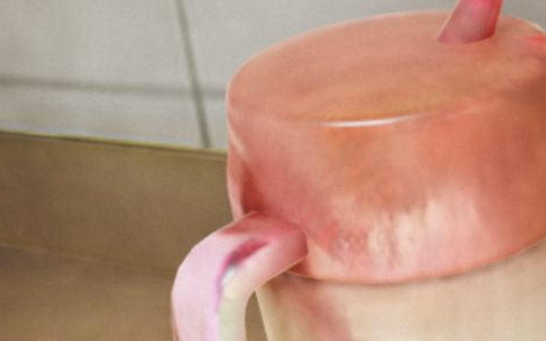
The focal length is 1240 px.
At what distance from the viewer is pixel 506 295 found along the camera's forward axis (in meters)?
0.26

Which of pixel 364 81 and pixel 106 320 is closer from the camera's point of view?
pixel 364 81

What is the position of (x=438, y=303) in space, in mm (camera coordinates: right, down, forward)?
(34, 28, 259)

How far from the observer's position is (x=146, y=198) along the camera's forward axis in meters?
0.45

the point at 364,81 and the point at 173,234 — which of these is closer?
the point at 364,81

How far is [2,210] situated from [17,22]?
8.4 centimetres

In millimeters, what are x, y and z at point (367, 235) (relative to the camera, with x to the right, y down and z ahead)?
(19, 13, 252)

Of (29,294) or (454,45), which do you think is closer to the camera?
(454,45)

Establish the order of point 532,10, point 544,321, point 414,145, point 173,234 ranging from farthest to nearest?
point 173,234 > point 532,10 > point 544,321 > point 414,145

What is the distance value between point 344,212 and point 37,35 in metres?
0.23

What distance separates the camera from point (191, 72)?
1.370 ft

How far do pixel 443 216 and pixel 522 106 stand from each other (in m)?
0.03

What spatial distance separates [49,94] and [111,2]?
0.05 meters

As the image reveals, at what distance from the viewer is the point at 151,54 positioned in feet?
1.39

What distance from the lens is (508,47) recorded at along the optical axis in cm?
26.8

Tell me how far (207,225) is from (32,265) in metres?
0.09

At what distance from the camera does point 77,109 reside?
0.46 m

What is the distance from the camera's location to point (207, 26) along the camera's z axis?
1.330 feet

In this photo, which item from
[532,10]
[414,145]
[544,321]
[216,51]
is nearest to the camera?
[414,145]

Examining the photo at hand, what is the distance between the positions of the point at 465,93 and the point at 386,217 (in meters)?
0.03

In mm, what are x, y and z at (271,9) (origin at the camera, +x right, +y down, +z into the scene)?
(0, -50, 389)

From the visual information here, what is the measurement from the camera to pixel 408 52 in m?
0.27

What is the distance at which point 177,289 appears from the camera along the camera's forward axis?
25.6 cm
